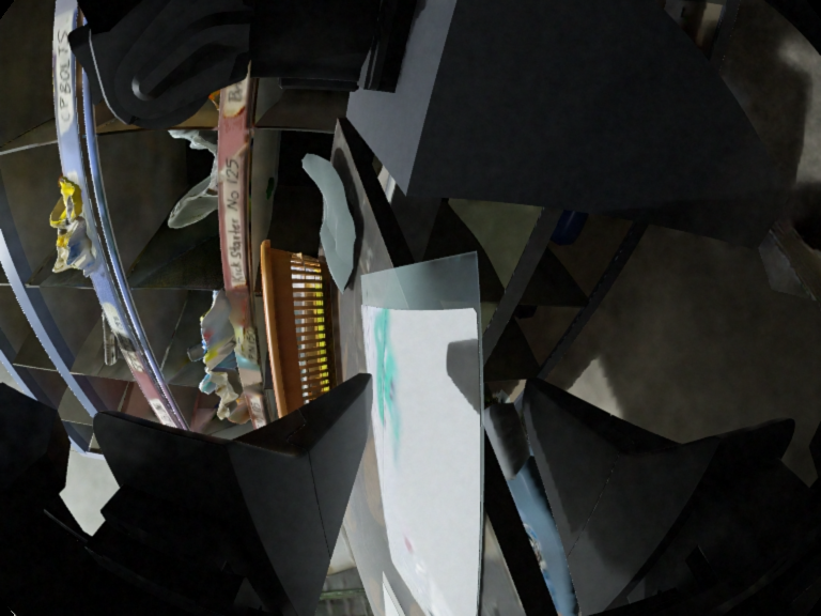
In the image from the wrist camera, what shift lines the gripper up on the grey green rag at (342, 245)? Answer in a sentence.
Before approaching the grey green rag at (342, 245), the arm must first move 59mm to the left and 34mm up.

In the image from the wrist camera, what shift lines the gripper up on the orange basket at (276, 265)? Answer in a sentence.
Before approaching the orange basket at (276, 265), the arm must first move 133mm to the left and 12mm up.

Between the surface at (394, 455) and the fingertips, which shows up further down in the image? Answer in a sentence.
In the image, the surface at (394, 455) appears further down.

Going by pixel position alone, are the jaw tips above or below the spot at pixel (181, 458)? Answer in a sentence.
In the photo, the jaw tips are above the spot at pixel (181, 458).

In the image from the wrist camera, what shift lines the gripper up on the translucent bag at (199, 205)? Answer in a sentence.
Before approaching the translucent bag at (199, 205), the arm must first move 287mm to the left and 75mm up.

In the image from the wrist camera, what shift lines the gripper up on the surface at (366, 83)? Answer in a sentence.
Before approaching the surface at (366, 83), the arm must first move 36mm to the left and 118mm up.

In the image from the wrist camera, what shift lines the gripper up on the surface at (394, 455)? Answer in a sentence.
Before approaching the surface at (394, 455), the arm must first move 23mm to the left and 71mm down.

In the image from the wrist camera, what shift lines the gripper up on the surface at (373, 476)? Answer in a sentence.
Before approaching the surface at (373, 476), the arm must first move 44mm to the left and 137mm down.

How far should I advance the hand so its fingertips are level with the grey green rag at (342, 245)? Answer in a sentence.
Moving straight along its axis, the tool tip reaches the level of the grey green rag at (342, 245) after 115mm.

